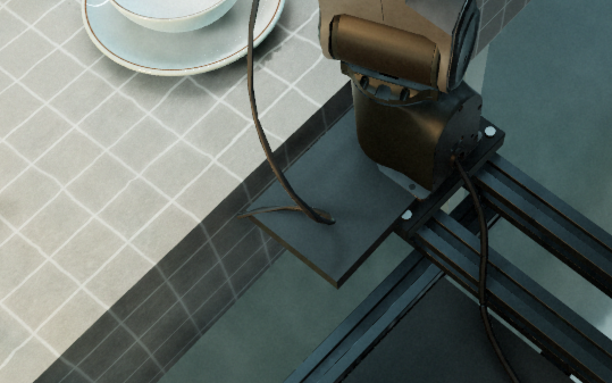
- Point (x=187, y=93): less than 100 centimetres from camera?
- yes
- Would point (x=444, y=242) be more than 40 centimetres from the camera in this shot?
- yes
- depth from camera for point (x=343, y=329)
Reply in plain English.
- Close to 60.8 centimetres.
